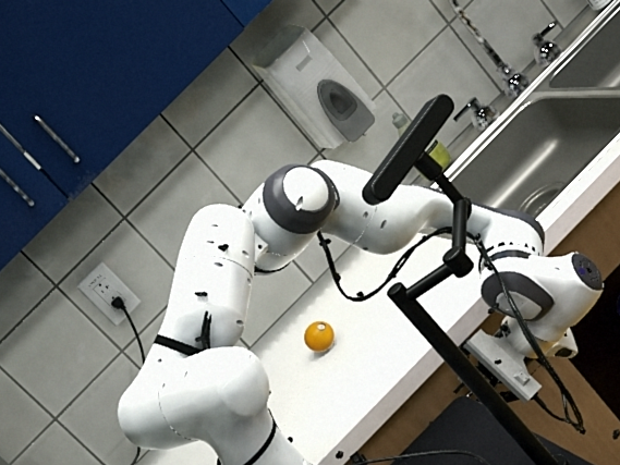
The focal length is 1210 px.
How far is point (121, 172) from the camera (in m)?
2.518
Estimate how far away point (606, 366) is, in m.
2.688
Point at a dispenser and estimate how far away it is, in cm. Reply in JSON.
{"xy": [333, 100], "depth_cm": 249.9}
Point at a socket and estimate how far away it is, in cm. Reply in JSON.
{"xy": [104, 282], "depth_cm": 254.5}
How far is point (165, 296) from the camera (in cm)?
259.5
